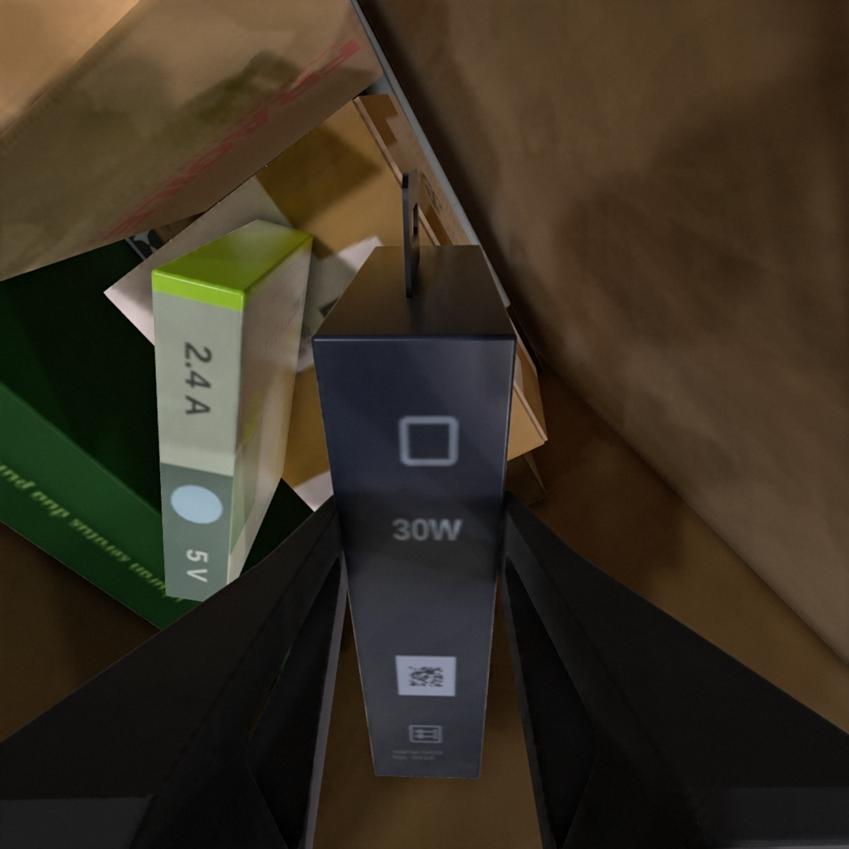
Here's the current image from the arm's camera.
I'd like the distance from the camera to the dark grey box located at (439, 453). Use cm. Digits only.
9.2
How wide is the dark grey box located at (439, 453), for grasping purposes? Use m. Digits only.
0.036
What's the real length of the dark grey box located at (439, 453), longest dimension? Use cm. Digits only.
16.9
